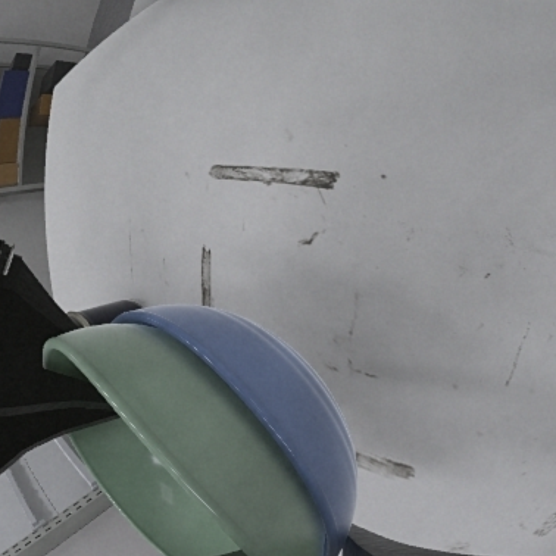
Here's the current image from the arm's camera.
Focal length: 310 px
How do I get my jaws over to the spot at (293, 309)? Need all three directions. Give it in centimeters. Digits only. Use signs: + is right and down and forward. (-1.8, -11.0, 13.0)
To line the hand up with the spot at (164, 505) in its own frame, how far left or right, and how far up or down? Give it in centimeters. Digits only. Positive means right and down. (-8.6, 1.4)
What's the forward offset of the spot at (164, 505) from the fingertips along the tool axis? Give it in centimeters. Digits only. 3.8
